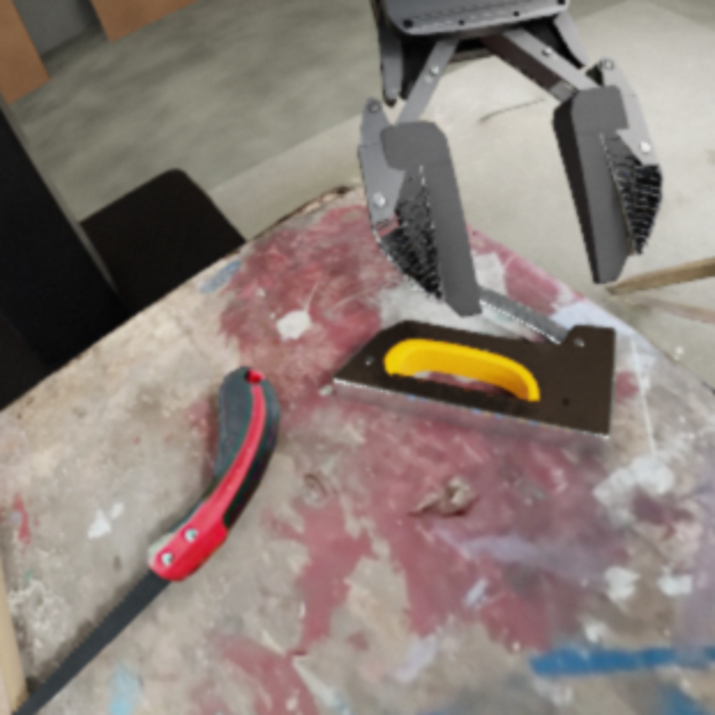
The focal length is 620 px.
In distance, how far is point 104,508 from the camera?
37.6 cm

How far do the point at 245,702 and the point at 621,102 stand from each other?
1.126ft

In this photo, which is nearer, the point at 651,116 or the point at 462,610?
the point at 462,610

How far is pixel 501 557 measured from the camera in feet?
1.035

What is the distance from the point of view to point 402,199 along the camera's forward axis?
0.811 feet

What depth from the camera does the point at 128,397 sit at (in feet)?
1.415

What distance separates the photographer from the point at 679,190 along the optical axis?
1102mm

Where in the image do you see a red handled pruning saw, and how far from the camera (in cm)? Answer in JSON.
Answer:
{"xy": [243, 443], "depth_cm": 36.5}

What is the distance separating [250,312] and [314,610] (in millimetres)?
232

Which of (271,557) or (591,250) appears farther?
(271,557)

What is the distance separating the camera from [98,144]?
1.693 m

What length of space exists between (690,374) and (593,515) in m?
0.116

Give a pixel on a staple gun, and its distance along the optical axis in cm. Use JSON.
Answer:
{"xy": [557, 370], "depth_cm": 35.2}

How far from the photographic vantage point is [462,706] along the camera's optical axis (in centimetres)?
27.1

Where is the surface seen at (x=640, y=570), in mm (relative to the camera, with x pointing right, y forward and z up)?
(151, 293, -114)

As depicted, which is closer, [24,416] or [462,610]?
[462,610]

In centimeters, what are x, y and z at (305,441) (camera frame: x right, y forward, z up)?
(-3.2, 38.3, -5.3)

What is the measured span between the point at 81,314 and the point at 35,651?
556 mm

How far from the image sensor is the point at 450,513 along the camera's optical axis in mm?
337
